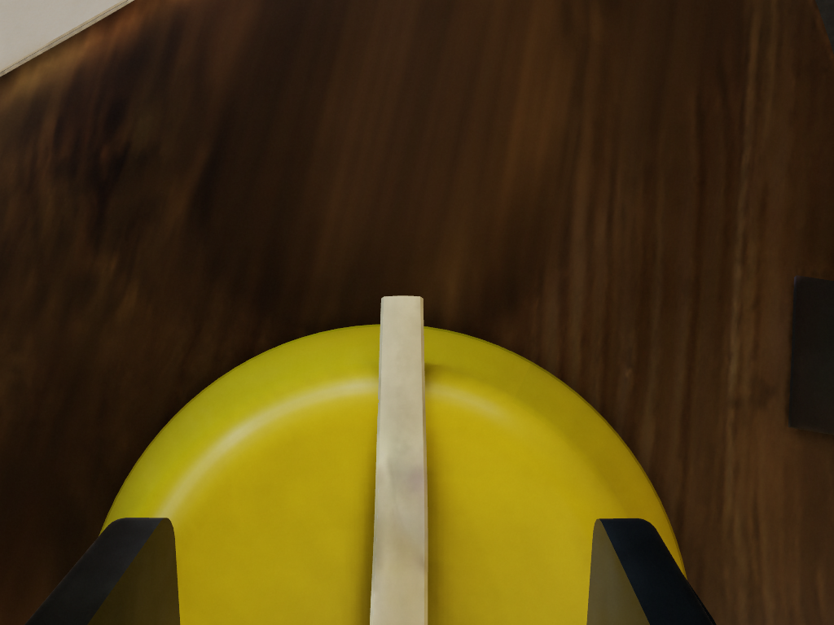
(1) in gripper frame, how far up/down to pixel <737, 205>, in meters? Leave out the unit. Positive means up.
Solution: 0.029
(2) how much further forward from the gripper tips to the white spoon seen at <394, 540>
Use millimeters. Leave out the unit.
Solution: 70
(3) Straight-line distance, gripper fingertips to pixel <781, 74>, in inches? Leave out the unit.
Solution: 10.2
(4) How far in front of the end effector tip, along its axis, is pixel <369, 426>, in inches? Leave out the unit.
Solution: 3.5
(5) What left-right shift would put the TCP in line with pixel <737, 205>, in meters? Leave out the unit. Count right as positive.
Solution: 0.110
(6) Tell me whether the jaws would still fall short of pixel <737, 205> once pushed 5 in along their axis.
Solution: yes
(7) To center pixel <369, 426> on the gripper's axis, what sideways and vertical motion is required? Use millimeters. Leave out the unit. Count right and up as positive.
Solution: [-7, -12]
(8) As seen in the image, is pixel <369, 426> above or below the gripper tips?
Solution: above
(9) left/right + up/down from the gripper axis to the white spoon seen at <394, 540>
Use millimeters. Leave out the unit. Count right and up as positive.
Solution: [-1, -31]
